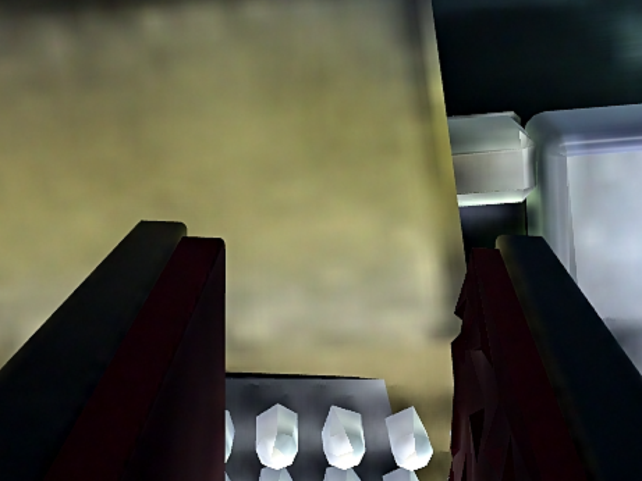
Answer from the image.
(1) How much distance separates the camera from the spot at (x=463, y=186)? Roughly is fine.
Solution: 13 cm.
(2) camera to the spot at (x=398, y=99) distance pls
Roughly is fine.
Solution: 11 cm.
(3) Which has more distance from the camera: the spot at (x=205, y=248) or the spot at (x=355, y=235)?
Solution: The spot at (x=355, y=235).
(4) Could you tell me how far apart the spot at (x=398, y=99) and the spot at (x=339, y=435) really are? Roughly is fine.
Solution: 4 cm.
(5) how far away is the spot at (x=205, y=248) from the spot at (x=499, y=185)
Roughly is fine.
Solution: 6 cm.
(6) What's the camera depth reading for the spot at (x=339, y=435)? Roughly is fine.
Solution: 11 cm.
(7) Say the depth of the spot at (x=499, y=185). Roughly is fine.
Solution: 13 cm.
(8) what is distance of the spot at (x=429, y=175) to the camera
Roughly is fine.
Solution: 11 cm.
